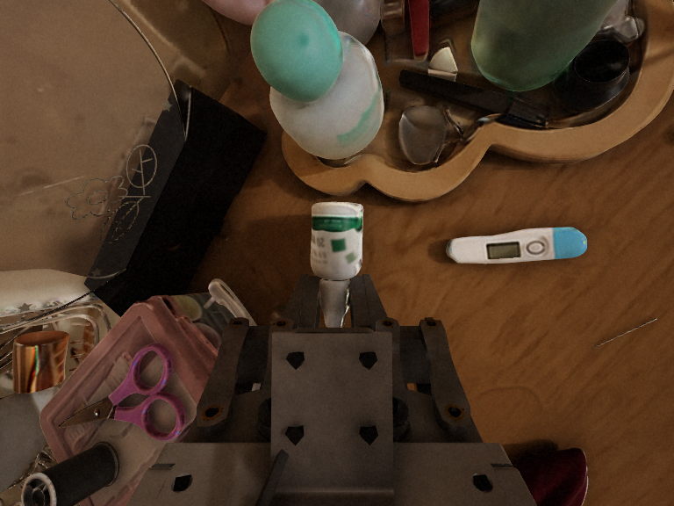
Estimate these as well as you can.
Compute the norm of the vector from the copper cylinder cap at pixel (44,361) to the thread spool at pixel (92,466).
11 cm
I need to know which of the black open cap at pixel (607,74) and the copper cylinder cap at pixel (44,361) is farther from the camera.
The copper cylinder cap
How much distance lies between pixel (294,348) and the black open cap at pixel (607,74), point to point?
23 cm
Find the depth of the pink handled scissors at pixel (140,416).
18 cm
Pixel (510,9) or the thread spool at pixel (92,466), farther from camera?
The thread spool at pixel (92,466)
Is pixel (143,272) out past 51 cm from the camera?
No
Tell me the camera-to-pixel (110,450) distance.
19 cm
